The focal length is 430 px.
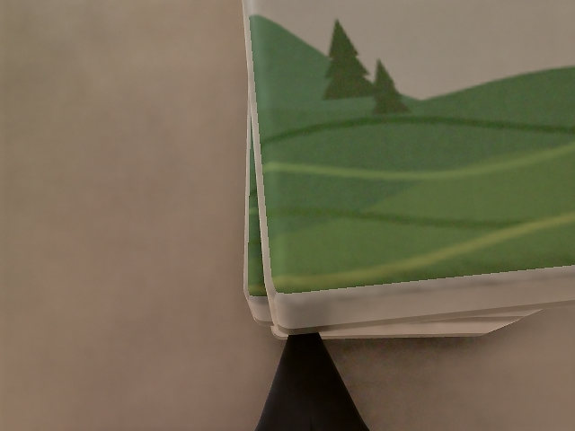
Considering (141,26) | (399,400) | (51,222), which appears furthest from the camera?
(141,26)

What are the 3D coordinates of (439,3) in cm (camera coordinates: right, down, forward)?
(2.2, -3.0, 6.2)

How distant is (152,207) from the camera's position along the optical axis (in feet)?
0.434

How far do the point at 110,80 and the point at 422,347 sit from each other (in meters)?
0.134

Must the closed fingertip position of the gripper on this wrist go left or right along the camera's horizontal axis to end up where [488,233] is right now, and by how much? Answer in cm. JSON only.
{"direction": "right", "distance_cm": 1.8}

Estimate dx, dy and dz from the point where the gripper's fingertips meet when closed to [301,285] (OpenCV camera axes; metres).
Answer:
(-0.002, -0.021, -0.052)

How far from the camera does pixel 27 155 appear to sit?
14.0cm

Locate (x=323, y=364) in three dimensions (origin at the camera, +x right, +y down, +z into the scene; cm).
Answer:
(0.6, 2.6, 7.6)

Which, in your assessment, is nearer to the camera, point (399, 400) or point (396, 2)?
point (396, 2)

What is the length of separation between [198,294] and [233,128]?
56mm

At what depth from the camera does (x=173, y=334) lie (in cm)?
11.7

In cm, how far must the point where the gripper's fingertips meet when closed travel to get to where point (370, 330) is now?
1.7

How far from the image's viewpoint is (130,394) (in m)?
0.111

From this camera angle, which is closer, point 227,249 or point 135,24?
point 227,249

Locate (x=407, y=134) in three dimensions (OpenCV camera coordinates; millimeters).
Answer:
(15, -10, 53)

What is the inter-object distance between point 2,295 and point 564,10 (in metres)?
0.143

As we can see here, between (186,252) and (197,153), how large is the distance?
0.111 ft

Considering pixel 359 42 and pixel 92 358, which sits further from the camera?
pixel 92 358

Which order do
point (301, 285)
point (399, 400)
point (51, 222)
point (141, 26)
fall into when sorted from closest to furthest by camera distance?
point (301, 285) → point (399, 400) → point (51, 222) → point (141, 26)

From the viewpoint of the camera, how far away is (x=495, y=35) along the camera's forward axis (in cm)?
5.9

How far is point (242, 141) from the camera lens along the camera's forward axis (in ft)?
0.467

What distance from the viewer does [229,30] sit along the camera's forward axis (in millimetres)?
163

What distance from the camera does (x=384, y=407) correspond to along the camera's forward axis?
0.109 m

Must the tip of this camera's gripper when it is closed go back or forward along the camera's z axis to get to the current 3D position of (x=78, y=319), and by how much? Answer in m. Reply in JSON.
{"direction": "forward", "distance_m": 0.021}

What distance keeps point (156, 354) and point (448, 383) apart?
76 millimetres

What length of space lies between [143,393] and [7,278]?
0.172 feet

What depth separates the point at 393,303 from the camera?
51 millimetres
